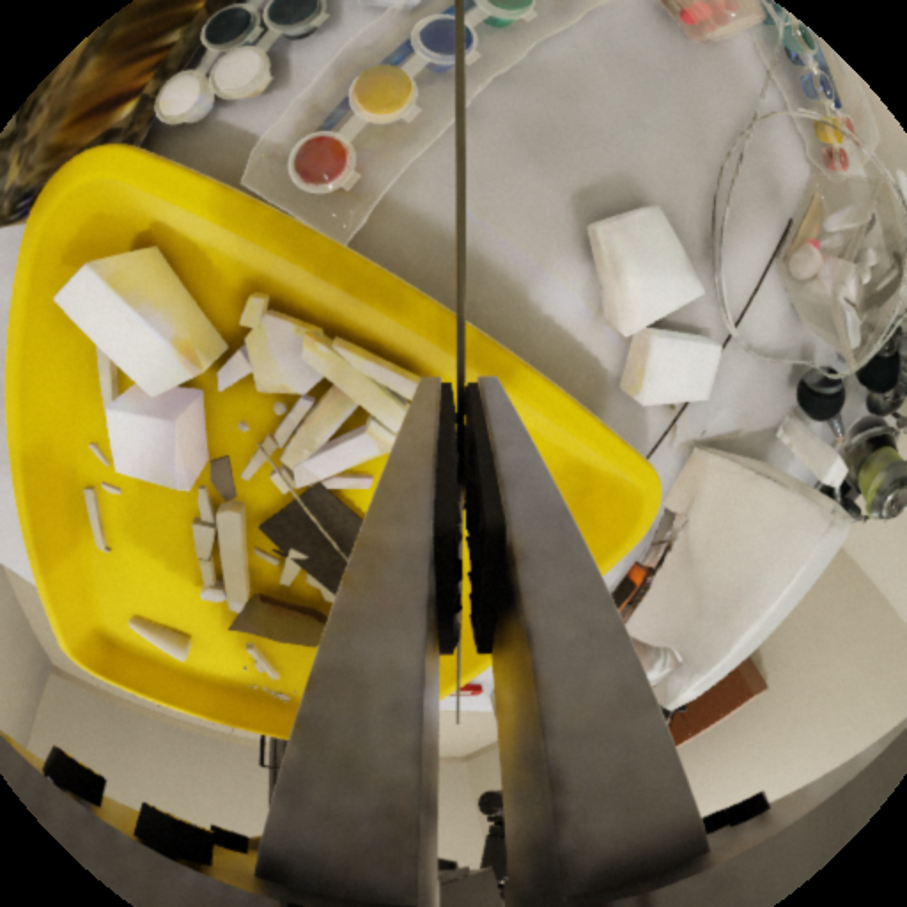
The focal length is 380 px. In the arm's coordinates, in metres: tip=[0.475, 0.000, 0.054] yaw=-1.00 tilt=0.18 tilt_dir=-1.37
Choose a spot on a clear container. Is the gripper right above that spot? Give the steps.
Clear container: at (819, 240)
Where the gripper would land: (430, 358)
Error right in the picture ≈ 0.191 m
Error up in the picture ≈ 0.072 m
Picture right, in the arm's axes = (cos(yaw), sin(yaw)) = (cos(-1.00), sin(-1.00)) = (0.540, -0.841)
Picture up, in the arm's axes = (-sin(yaw), cos(yaw)) = (0.841, 0.540)
Move = error right × picture right + error up × picture up = 0.191 × (0.540, -0.841) + 0.072 × (0.841, 0.540) = (0.164, -0.122) m
New position = tip + move = (0.475, 0.000) + (0.164, -0.122) = (0.639, -0.122) m
Distance to move = √(0.164² + (-0.122)²) = 0.204 m
Lined up (within 0.02 m)? 0.204 ≥ 0.02, so no
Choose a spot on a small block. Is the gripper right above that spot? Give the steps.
Small block: at (799, 433)
Where the gripper would land: (430, 358)
Error right in the picture ≈ 0.247 m
Error up in the picture ≈ -0.048 m
Picture right, in the arm's axes = (cos(yaw), sin(yaw)) = (cos(-1.00), sin(-1.00)) = (0.540, -0.841)
Picture up, in the arm's axes = (-sin(yaw), cos(yaw)) = (0.841, 0.540)
Move = error right × picture right + error up × picture up = 0.247 × (0.540, -0.841) + (-0.048) × (0.841, 0.540) = (0.093, -0.234) m
New position = tip + move = (0.475, 0.000) + (0.093, -0.234) = (0.568, -0.234) m
Distance to move = √(0.093² + (-0.234)²) = 0.252 m
Lined up (within 0.02 m)? 0.252 ≥ 0.02, so no
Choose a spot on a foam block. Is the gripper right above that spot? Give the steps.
Foam block: at (149, 454)
Where the gripper would land: (430, 358)
Error right in the picture ≈ -0.104 m
Error up in the picture ≈ -0.018 m
Picture right, in the arm's axes = (cos(yaw), sin(yaw)) = (cos(-1.00), sin(-1.00)) = (0.540, -0.841)
Picture up, in the arm's axes = (-sin(yaw), cos(yaw)) = (0.841, 0.540)
Move = error right × picture right + error up × picture up = -0.104 × (0.540, -0.841) + (-0.018) × (0.841, 0.540) = (-0.071, 0.078) m
New position = tip + move = (0.475, 0.000) + (-0.071, 0.078) = (0.404, 0.078) m
Distance to move = √((-0.071)² + 0.078²) = 0.105 m
Lined up (within 0.02 m)? 0.105 ≥ 0.02, so no
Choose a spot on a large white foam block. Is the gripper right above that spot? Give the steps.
Large white foam block: at (760, 527)
Where the gripper would land: (430, 358)
Error right in the picture ≈ 0.191 m
Error up in the picture ≈ -0.093 m
Picture right, in the arm's axes = (cos(yaw), sin(yaw)) = (cos(-1.00), sin(-1.00)) = (0.540, -0.841)
Picture up, in the arm's axes = (-sin(yaw), cos(yaw)) = (0.841, 0.540)
Move = error right × picture right + error up × picture up = 0.191 × (0.540, -0.841) + (-0.093) × (0.841, 0.540) = (0.025, -0.211) m
New position = tip + move = (0.475, 0.000) + (0.025, -0.211) = (0.500, -0.211) m
Distance to move = √(0.025² + (-0.211)²) = 0.212 m
Lined up (within 0.02 m)? 0.212 ≥ 0.02, so no
